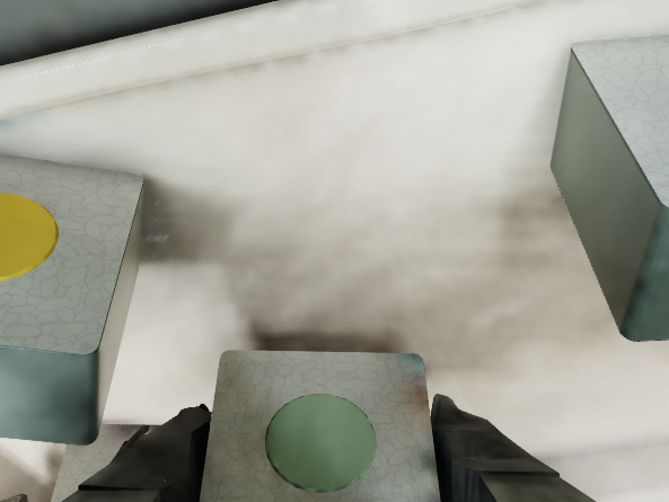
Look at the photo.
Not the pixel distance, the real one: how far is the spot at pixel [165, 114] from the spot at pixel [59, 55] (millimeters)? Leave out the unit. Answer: 20
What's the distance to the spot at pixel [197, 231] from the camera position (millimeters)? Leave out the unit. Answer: 124
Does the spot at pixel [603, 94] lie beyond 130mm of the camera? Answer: No.
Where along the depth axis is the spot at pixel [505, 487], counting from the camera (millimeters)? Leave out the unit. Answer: 99
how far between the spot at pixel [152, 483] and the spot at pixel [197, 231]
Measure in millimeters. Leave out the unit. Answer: 43
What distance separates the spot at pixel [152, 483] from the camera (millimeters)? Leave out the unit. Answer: 101
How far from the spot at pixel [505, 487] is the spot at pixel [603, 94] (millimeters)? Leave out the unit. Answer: 54
